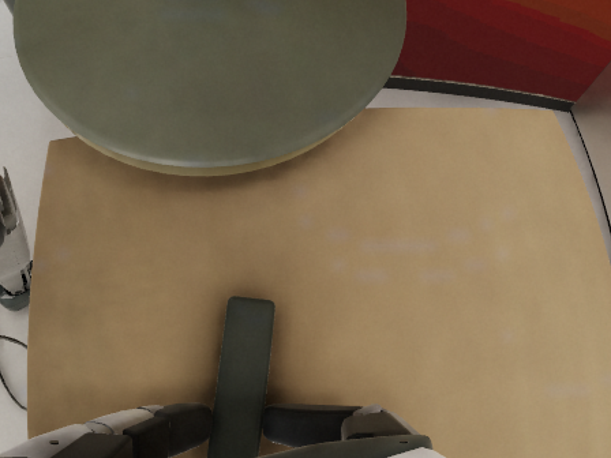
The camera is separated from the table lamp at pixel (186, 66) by 6.1 inches.
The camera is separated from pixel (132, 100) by 5.8 inches.
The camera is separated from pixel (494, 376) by 6.8 inches.
